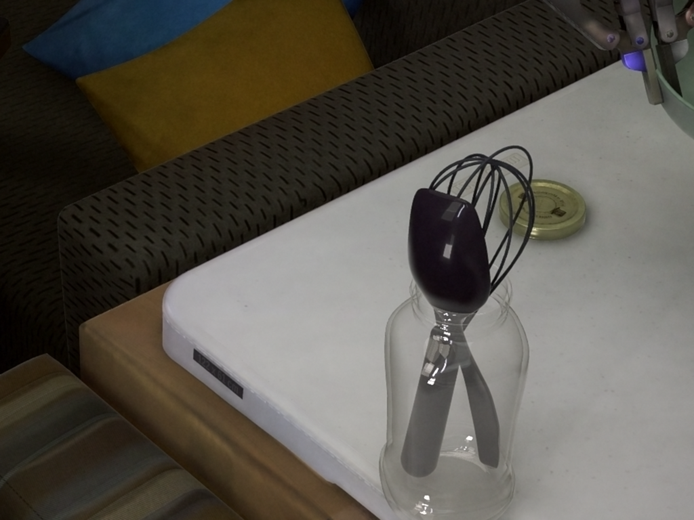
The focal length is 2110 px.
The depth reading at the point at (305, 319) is five feet.
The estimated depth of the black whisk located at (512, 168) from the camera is four feet.
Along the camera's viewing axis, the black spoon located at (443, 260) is four feet out.
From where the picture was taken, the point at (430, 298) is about four feet away.
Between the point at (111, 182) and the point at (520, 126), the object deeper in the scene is the point at (111, 182).
